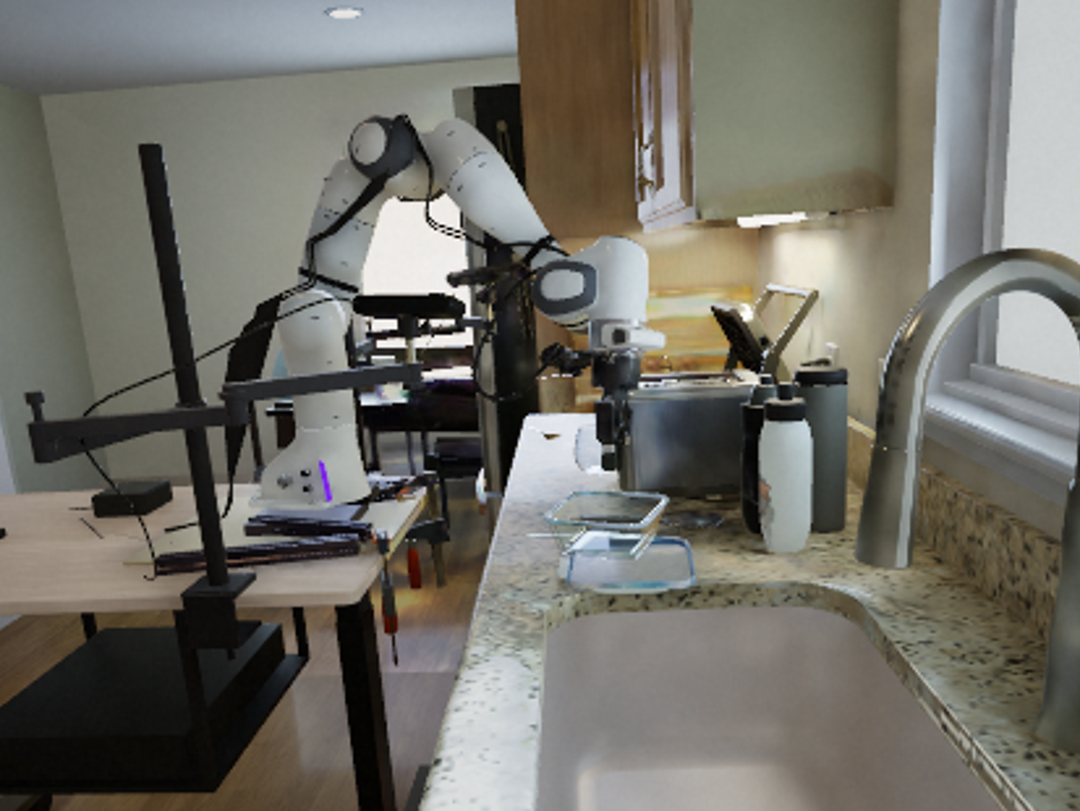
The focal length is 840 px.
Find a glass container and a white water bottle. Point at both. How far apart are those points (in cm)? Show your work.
Glass container: pixel (636, 511), depth ≈ 126.3 cm
White water bottle: pixel (791, 503), depth ≈ 115.2 cm
Difference in the image plane ≈ 19.9 cm
Depth difference = 126.3 − 115.2 = 11.1 cm
Total distance = √(difference in the image plane² + depth difference²) = √(19.9² + 11.1²) = 22.8 cm
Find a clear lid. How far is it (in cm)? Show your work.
Position in the image: (597, 574)
Edge pixels: (564, 581), (692, 558)
Size in the image = √((692 − 564)² + (581 − 558)²) = 130 px
Actual size ≈ 18.2 cm
Distance = focal length × actual size ÷ size in the image = 840 × 18.2 ÷ 130 = 117.6 cm
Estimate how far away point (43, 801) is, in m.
2.184
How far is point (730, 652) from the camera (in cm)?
110.9
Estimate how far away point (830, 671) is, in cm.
107.7
